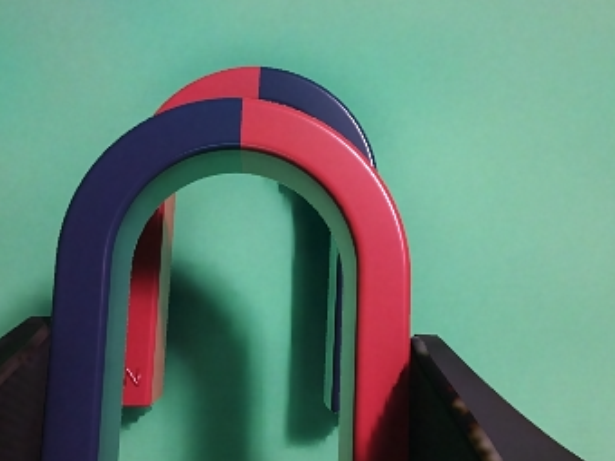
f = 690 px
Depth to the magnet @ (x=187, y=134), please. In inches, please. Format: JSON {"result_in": 4.5}
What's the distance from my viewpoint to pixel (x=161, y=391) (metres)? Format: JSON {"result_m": 0.169}
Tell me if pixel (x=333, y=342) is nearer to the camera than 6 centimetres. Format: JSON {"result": false}
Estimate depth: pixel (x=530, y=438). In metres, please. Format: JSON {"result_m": 0.086}
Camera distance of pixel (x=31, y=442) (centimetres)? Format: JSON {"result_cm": 10.4}
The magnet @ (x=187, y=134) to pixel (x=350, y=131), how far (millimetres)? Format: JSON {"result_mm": 57}
